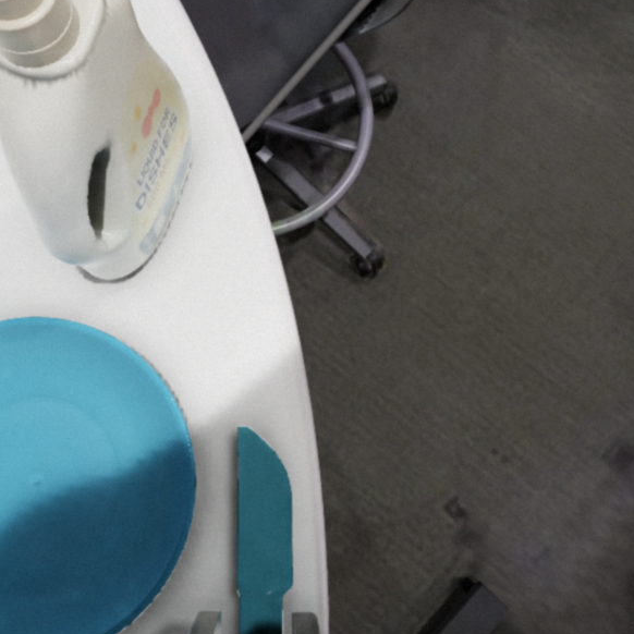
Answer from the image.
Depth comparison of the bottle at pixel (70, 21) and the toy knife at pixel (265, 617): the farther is the toy knife.
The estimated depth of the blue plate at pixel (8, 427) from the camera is 15.8 centimetres.
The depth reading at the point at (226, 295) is 17.2 centimetres.
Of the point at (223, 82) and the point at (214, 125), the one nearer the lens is the point at (214, 125).
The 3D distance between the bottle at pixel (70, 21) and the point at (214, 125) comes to 8.8 centimetres.
